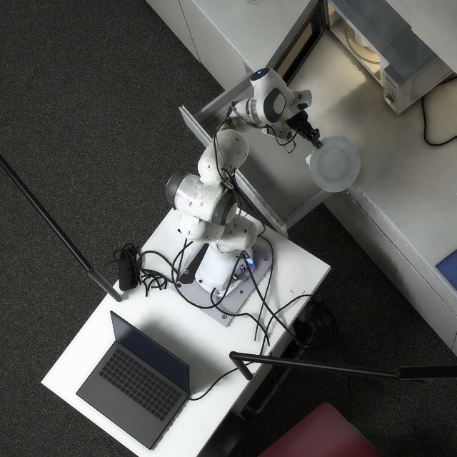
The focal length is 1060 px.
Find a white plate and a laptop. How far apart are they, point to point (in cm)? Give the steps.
White plate: at (340, 151), depth ≈ 351.4 cm
Laptop: at (123, 381), depth ≈ 360.4 cm
Offset across the image ≈ 106.6 cm
Depth offset = 360.4 - 351.4 = 9.0 cm
Distance = √(offset across the image² + depth offset²) = √(106.6² + 9.0²) = 107.0 cm
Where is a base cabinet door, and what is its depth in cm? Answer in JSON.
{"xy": [171, 14], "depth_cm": 447.3}
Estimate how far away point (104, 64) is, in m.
4.87
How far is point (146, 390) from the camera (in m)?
3.58
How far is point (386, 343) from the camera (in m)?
4.30
